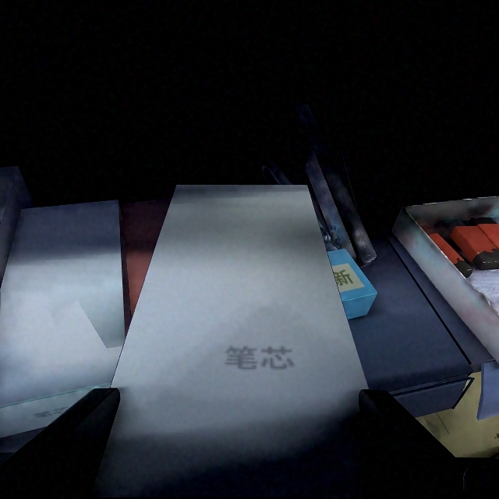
How far in the gripper's pointing direction does the red black block seen at 475,252 lie beyond the fingertips? Reply in plain English. Answer: Ignoring sideways offset, the red black block seen at 475,252 is ahead of the fingertips along the gripper's axis by 18.6 centimetres.
Estimate the left/right move needed to align the gripper with the red black block seen at 475,252. Reply in plain English. Answer: The sideways correction needed to align the end effector with the red black block seen at 475,252 is 18.2 centimetres to the right.
How much up-down offset separates the red black block seen at 475,252 from the TCP's approach line in the tool frame? Reply in plain English. Answer: In the gripper's frame, the red black block seen at 475,252 sits relative to its pointing line, up or down, at 4.8 centimetres up.
